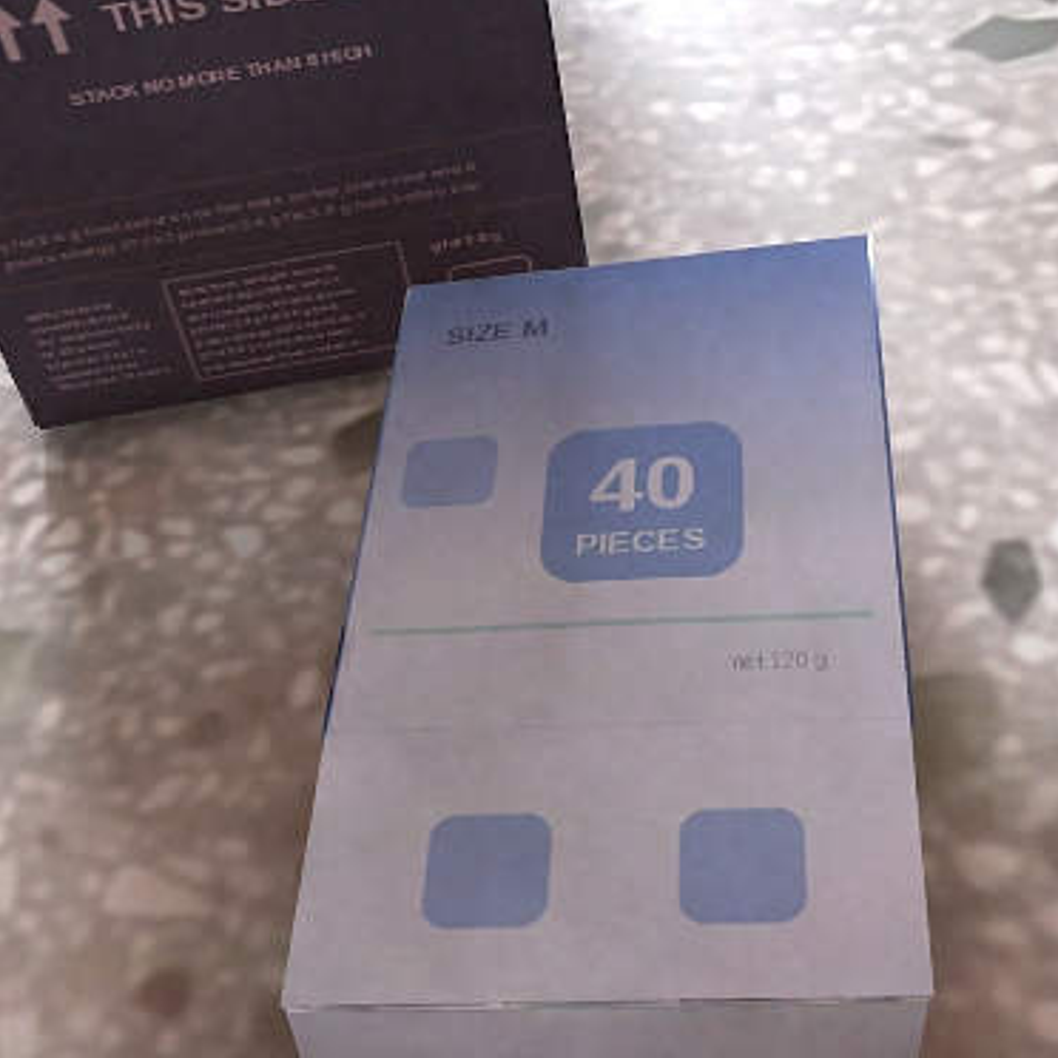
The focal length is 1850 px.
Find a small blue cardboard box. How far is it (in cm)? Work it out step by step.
Pixel: (558, 632)
Opposite edges: (338, 645), (906, 645)
Apparent size = 906 - 338 = 568 px
Real size: about 11.3 cm
Depth = focal length * real size / apparent size = 1850 * 11.3 / 568 = 36.8 cm
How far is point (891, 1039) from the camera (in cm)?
31.3
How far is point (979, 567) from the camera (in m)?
0.45
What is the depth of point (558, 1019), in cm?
31.5
